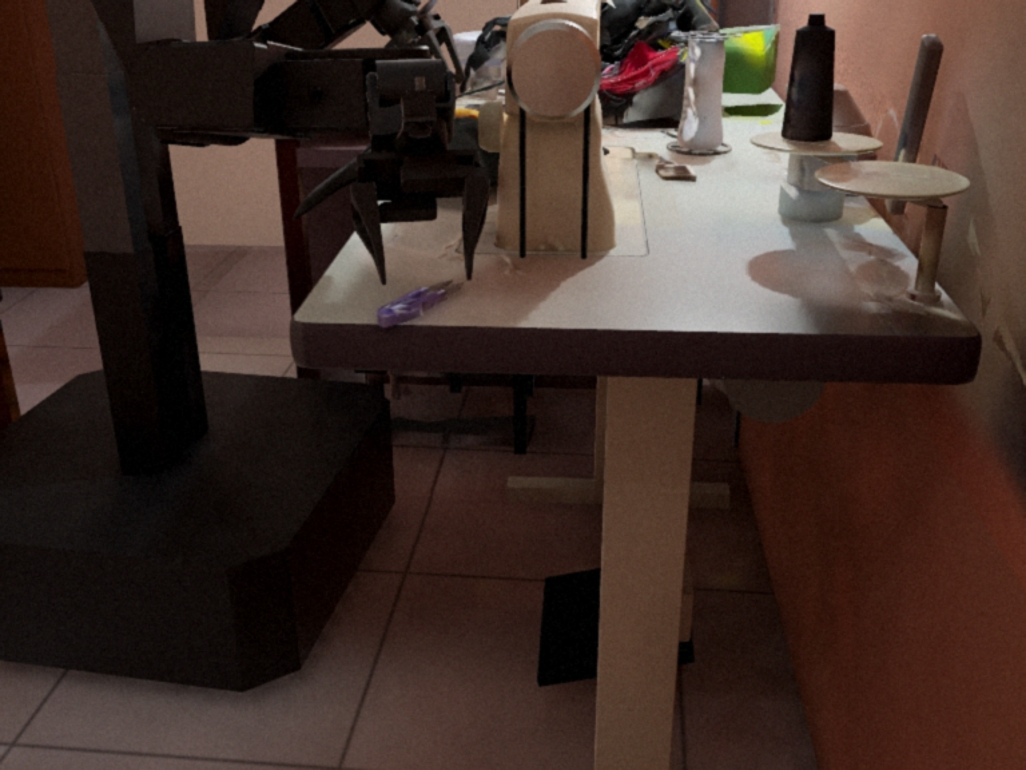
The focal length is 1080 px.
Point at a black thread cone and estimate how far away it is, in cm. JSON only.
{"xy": [806, 71], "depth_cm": 98.7}
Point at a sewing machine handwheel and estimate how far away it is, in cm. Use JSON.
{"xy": [537, 79], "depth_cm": 89.7}
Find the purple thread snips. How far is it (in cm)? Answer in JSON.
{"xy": [412, 304], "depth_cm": 86.4}
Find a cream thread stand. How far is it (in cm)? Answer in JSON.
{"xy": [875, 174], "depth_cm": 89.5}
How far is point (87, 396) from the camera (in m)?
1.921
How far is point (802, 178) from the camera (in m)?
1.066
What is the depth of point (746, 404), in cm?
106.9
